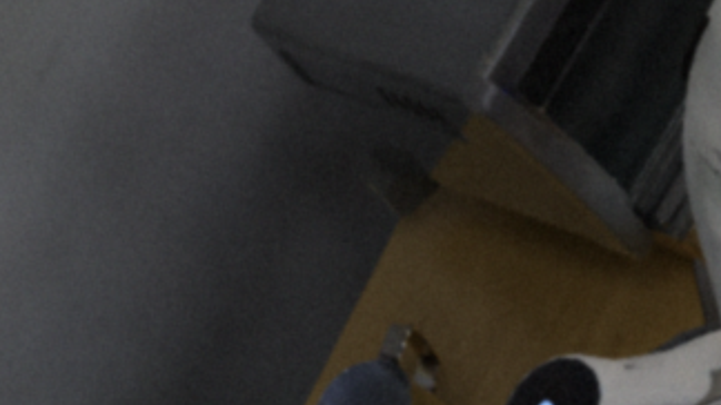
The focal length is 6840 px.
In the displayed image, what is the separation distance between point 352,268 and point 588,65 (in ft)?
1.459

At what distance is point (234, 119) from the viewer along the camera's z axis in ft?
15.171

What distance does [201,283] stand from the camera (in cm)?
462.5

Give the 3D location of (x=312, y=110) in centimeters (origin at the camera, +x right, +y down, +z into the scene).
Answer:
(-3.3, -6.3, 468.7)

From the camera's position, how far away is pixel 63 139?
4492 mm

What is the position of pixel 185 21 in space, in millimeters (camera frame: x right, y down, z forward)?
(-117, -121, 4568)

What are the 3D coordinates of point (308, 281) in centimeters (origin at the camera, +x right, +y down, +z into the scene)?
(-3.6, 5.4, 471.3)

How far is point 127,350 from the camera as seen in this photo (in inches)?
180.21

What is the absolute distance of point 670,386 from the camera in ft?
12.310

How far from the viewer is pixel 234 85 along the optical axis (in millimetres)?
4618

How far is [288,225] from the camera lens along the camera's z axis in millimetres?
4687

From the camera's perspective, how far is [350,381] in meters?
4.308

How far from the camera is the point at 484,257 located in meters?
4.403
